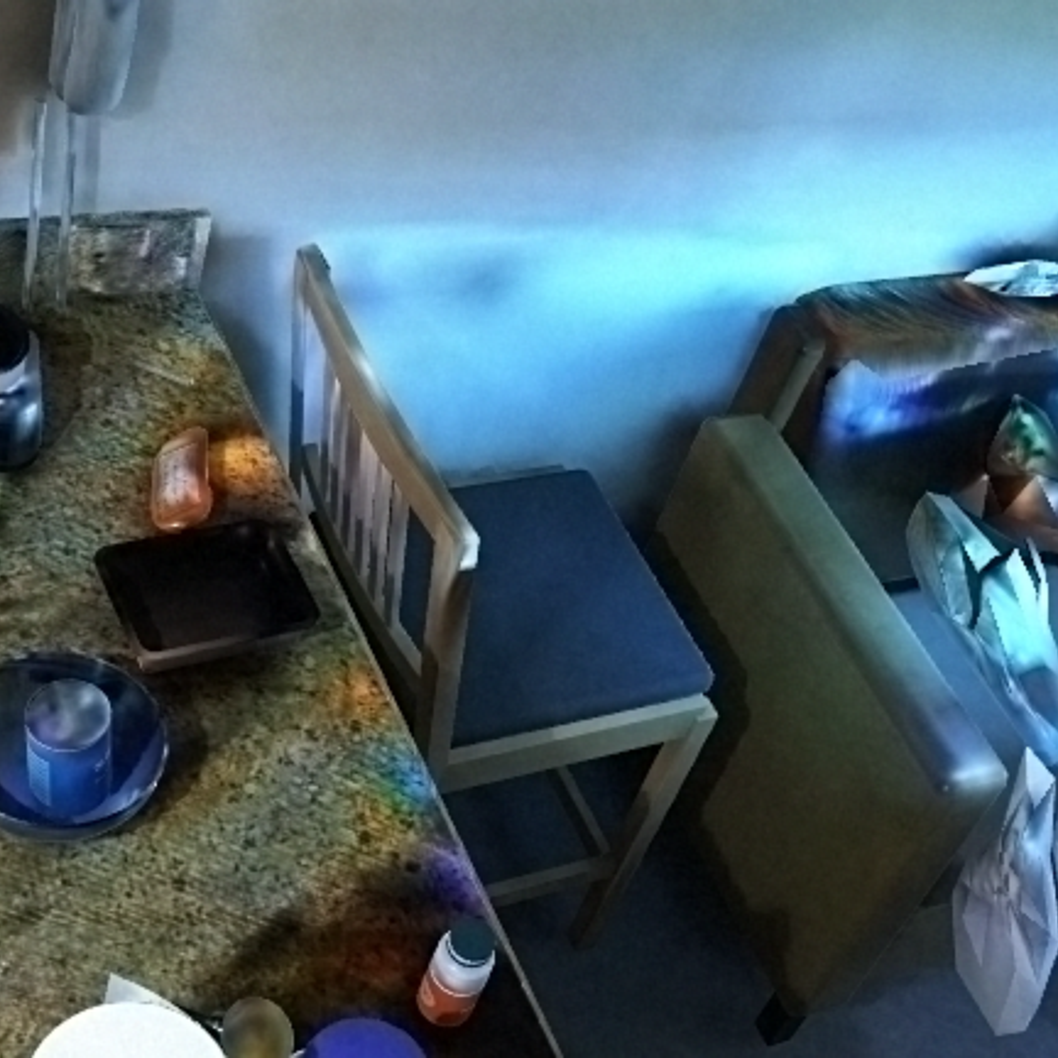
The real width of the dark rectangular container is roughly 0.19 meters.
To fit around the blue can, the fingers should spread 0.07 meters.
Checking the dark rectangular container against the blue can, the farther from the camera turns out to be the dark rectangular container.
